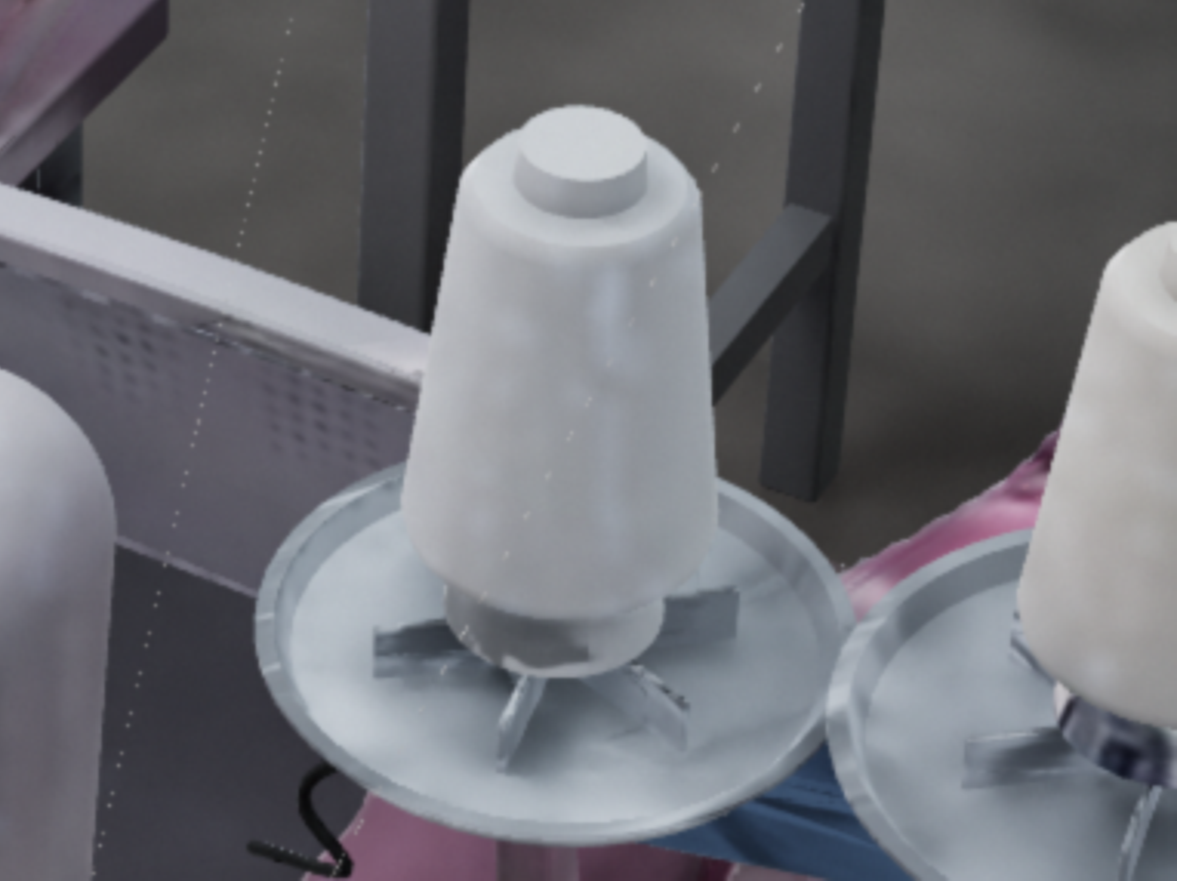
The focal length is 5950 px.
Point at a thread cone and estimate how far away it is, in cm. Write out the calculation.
Pixel: (549, 315)
Edges: (422, 391), (711, 391)
Span in the image = 711 - 422 = 289 px
True span ≈ 6.0 cm
Distance from the camera = focal length × true span / span in the image = 5950 × 6.0 / 289 = 123.5 cm
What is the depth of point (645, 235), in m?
1.210
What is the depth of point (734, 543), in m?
1.332
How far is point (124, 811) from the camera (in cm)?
212.1
